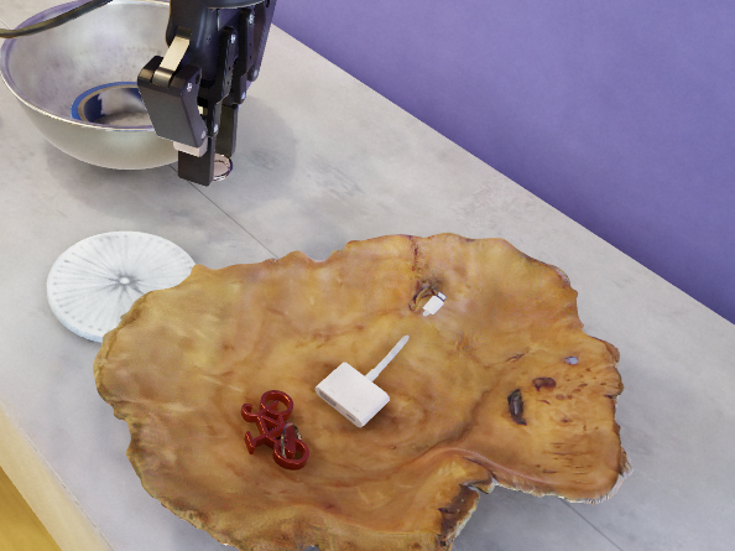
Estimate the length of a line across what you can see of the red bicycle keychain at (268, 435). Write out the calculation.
Actual span ≈ 3.2 cm
Edges: (245, 443), (296, 426)
Span in the image = √((296 - 245)² + (443 - 426)²) = 54 px
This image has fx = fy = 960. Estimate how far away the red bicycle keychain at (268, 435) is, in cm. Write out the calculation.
Distance = focal length · actual span / span in the image = 960 · 3.2 / 54 = 56.9 cm
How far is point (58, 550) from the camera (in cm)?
131.8
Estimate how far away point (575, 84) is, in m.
0.734
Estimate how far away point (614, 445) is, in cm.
52.5
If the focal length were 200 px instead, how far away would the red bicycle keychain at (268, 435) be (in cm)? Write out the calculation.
Distance = focal length · actual span / span in the image = 200 · 3.2 / 54 = 11.9 cm
